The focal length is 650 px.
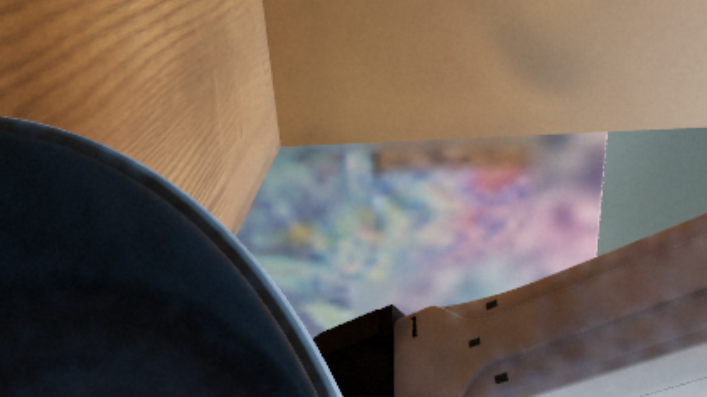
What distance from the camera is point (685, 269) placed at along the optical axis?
21.3 centimetres

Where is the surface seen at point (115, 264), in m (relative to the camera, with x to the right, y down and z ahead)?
(-0.050, 0.014, 0.138)

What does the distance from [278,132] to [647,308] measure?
0.666 metres

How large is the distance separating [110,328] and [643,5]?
2.502ft

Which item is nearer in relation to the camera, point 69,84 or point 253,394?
point 253,394

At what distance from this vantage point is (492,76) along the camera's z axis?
0.795 meters

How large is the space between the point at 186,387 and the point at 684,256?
0.166 meters

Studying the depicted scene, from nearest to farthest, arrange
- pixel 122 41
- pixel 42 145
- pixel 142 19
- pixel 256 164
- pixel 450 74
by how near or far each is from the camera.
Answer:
pixel 42 145
pixel 122 41
pixel 142 19
pixel 256 164
pixel 450 74

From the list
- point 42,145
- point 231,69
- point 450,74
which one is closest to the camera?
point 42,145

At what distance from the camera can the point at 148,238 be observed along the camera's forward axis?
0.117 m

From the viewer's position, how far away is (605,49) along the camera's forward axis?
2.537ft

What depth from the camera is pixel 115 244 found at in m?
0.128

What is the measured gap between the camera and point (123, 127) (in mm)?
385

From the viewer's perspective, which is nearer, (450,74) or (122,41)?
(122,41)

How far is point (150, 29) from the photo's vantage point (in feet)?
1.411

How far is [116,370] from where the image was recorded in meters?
0.151

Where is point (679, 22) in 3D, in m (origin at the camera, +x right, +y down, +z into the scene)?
(0.388, -0.210, 0.755)

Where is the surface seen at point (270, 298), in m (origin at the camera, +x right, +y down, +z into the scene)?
(-0.010, 0.012, 0.081)

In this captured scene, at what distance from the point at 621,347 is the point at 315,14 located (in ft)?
2.089

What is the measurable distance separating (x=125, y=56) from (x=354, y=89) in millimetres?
445

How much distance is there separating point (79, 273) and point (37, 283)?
12 mm

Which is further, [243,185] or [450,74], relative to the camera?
[450,74]

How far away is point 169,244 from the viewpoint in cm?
11.4
